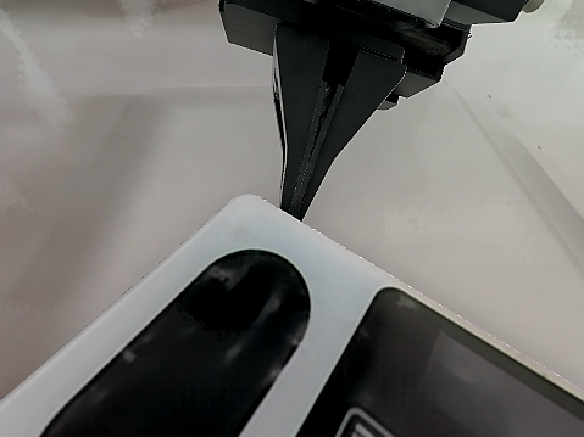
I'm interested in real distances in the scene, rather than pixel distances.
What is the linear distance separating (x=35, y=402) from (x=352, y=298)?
4.06 inches

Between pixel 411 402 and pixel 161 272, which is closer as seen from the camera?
pixel 411 402

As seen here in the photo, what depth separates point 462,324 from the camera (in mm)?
103

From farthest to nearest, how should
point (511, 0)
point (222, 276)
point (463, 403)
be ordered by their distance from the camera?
1. point (222, 276)
2. point (463, 403)
3. point (511, 0)

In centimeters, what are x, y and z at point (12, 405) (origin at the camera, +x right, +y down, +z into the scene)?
(-8.2, 5.5, 9.3)

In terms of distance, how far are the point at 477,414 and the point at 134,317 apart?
0.375 feet

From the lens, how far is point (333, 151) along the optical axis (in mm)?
123

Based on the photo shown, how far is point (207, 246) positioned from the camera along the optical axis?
124mm

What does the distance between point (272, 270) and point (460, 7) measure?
0.326ft

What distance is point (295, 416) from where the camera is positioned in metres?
0.09

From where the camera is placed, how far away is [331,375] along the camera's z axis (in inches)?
3.76

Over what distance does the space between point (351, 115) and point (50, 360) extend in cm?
13.5

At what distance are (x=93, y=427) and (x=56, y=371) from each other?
2.3 cm

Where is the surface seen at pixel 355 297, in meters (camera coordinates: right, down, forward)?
(0.024, 0.029, 0.110)

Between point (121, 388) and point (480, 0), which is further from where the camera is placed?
point (121, 388)

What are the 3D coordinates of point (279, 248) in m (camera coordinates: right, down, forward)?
(-0.005, 0.012, 0.122)

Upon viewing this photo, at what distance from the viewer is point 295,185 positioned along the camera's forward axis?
0.13m

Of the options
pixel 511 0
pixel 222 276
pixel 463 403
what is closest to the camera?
pixel 511 0

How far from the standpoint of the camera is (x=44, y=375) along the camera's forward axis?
9.8 centimetres

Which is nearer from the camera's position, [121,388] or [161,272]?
[121,388]

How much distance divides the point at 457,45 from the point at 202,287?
0.14m

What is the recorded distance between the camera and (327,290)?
0.11 m

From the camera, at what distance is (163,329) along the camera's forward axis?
105 millimetres
